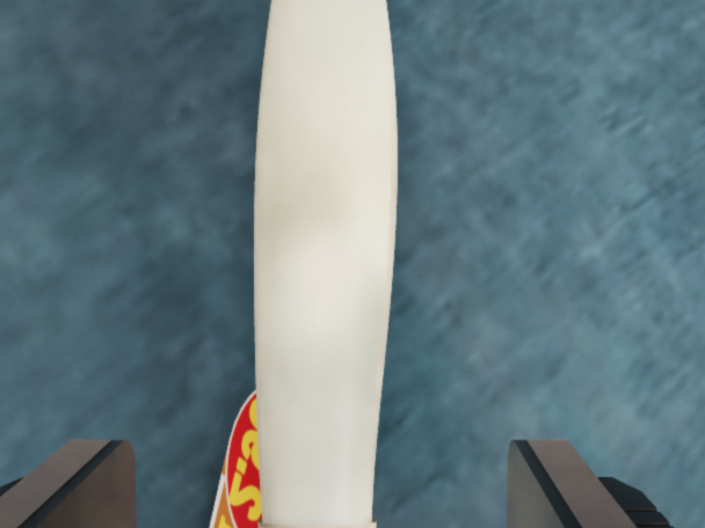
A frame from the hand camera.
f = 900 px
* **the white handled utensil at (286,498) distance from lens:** 13.4 cm.
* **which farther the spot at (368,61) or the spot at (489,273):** The spot at (489,273).
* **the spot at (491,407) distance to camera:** 18.4 cm.
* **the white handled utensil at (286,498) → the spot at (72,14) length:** 12.3 cm.
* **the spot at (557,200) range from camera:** 19.1 cm.
